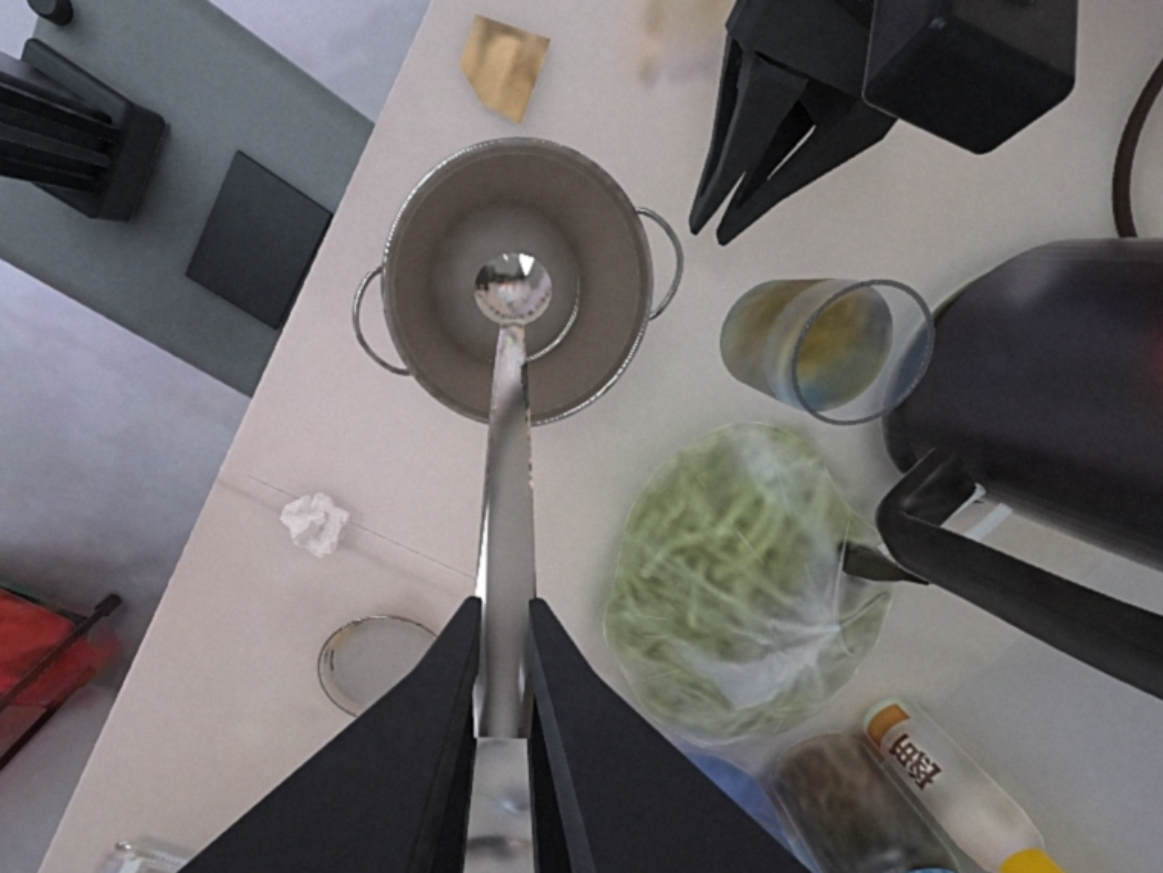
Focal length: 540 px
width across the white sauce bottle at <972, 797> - 48 mm
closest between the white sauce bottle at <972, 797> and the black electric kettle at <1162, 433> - the black electric kettle
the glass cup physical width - 71 mm
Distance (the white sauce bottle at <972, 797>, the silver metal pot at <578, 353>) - 407 mm
